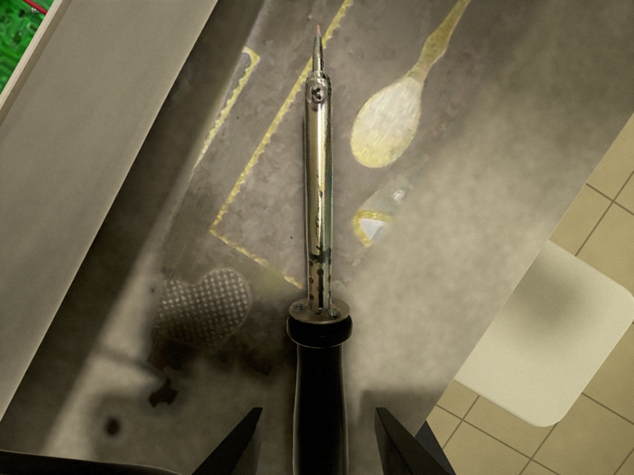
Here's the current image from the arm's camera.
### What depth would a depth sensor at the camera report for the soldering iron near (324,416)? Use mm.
85

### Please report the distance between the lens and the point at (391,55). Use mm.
97

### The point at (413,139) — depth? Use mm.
99

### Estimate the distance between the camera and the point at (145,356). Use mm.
106

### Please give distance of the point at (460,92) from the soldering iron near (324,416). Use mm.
143

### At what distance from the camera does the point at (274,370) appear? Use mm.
107

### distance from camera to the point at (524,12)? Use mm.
96

